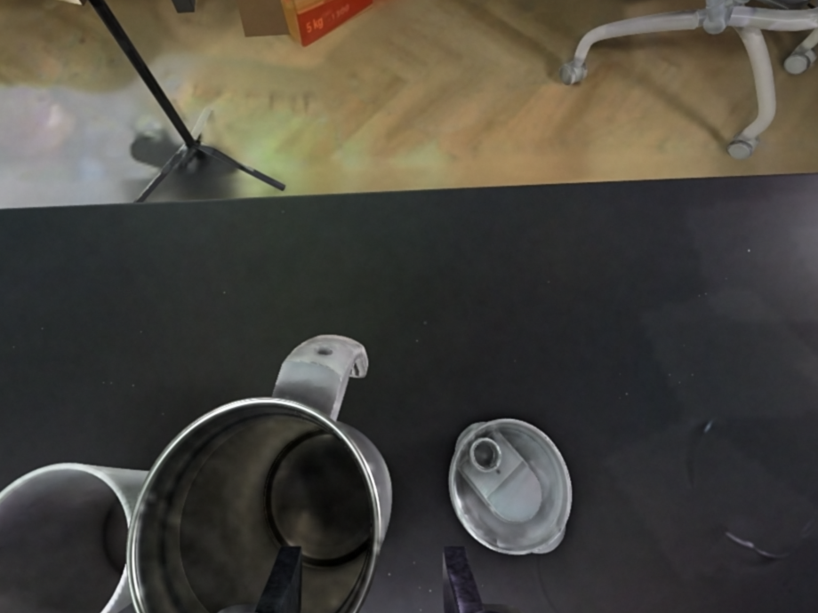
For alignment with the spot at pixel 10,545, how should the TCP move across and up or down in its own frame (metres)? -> 0.202m left, 0.047m down
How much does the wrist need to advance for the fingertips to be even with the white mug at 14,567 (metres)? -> 0.118m
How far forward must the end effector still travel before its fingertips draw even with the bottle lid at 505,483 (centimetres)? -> 20.7cm
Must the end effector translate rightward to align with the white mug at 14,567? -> no
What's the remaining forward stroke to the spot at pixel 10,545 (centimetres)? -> 11.7cm
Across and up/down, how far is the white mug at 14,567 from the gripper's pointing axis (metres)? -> 0.200m left, 0.060m down
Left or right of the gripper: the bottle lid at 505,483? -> right
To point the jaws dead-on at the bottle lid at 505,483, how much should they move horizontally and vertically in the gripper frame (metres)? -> 0.091m right, 0.048m down
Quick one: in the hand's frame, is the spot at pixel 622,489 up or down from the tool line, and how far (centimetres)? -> 5.6cm down
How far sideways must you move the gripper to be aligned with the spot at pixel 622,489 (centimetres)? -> 18.0cm right
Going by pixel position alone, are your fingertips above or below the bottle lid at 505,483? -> below
